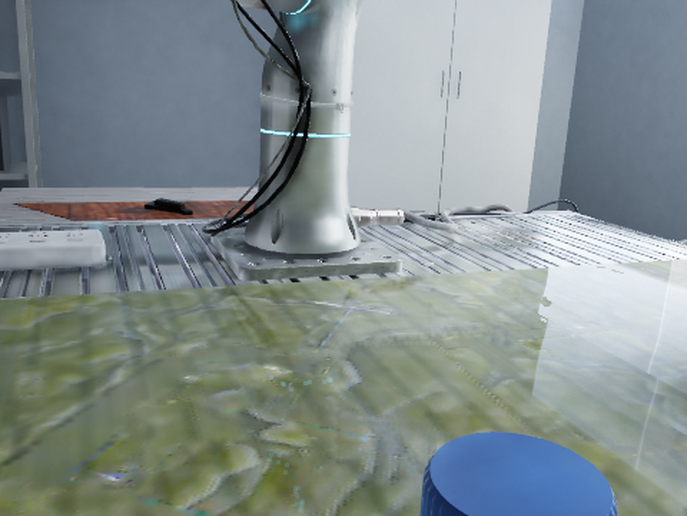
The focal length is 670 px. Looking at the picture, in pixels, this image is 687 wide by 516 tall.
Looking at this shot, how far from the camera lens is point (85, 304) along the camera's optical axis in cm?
72.2

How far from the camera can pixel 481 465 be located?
0.360ft

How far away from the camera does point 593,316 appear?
75.6 centimetres

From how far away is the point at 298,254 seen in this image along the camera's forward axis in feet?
2.973

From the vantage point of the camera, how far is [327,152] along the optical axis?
0.878m

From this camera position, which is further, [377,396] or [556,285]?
[556,285]

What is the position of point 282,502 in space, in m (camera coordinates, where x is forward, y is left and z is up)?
(0.399, 0.036, -0.145)

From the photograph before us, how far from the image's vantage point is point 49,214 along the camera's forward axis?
163.2cm

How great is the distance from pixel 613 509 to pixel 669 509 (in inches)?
14.19

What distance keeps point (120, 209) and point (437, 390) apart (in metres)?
1.343

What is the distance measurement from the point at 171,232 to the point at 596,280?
646mm

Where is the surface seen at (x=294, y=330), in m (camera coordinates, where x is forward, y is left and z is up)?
(0.673, 0.049, -0.072)

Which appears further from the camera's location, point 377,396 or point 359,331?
point 359,331

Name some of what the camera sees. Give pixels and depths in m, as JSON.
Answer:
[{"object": "white power strip", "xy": [78, 245], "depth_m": 0.844}]

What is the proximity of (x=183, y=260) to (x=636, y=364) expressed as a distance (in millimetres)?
596

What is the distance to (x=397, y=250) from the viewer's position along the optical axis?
3.395ft

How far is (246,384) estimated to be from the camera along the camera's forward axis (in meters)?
0.550

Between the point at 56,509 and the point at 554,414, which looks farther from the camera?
the point at 554,414
